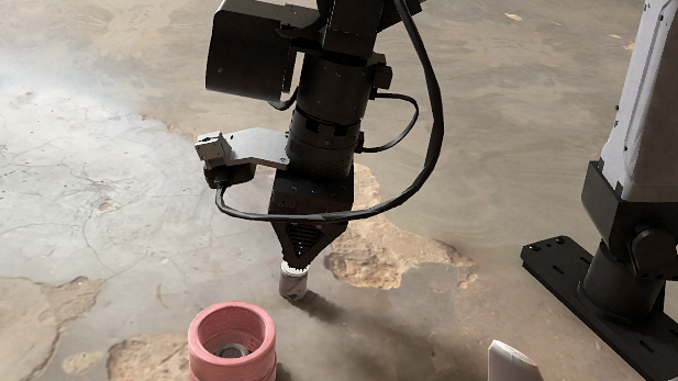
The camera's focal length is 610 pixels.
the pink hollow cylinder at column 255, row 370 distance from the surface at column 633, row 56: 387 millimetres
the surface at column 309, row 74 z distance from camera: 456 millimetres
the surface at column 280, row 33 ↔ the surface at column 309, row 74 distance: 42 millimetres
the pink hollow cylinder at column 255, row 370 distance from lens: 473 millimetres
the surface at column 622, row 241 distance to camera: 533 millimetres
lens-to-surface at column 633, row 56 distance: 488 millimetres
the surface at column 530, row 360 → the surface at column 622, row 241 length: 508 millimetres
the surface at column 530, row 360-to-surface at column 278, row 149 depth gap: 437 millimetres
